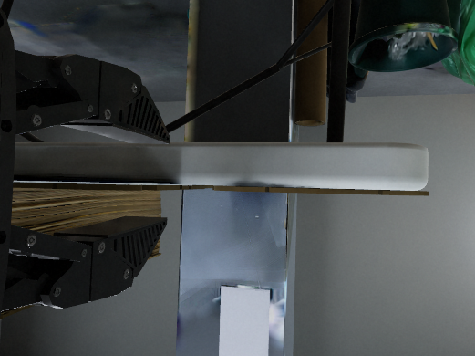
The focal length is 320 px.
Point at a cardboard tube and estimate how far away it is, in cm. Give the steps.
Location: (307, 77)
Edge pixels: (295, 86), (326, 87)
Apparent size = √((326 - 295)² + (87 - 86)²) = 31 px
True size ≈ 9.3 cm
Distance = focal length · true size / apparent size = 320 · 9.3 / 31 = 96.0 cm
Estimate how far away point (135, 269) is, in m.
0.162
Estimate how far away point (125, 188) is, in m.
0.254
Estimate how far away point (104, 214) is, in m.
0.703
